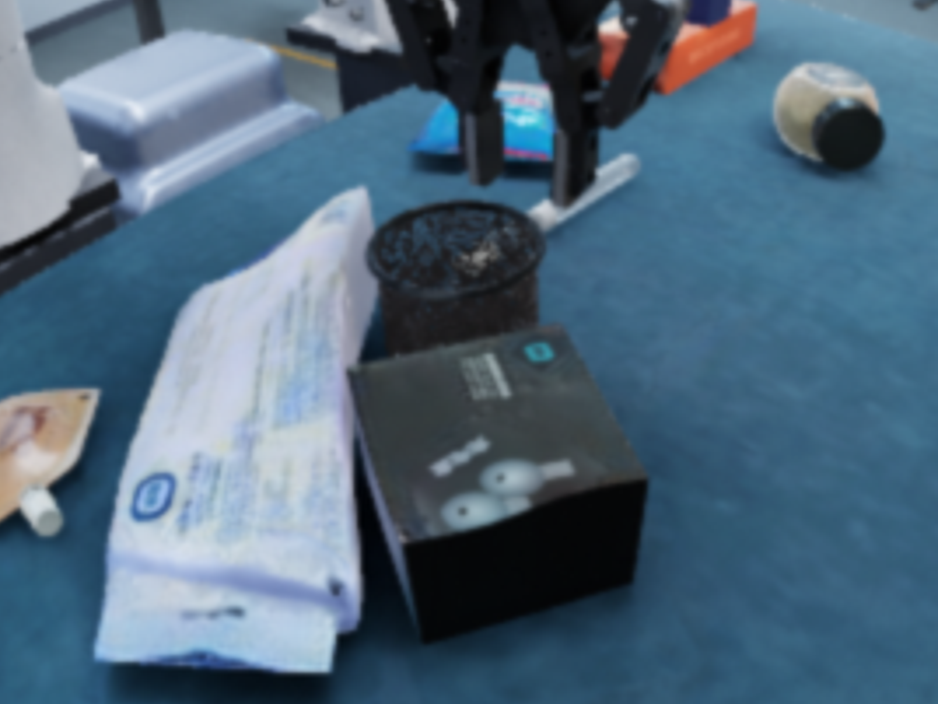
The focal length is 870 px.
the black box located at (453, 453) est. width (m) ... 0.102
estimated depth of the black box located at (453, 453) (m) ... 0.342
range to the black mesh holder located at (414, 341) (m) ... 0.426
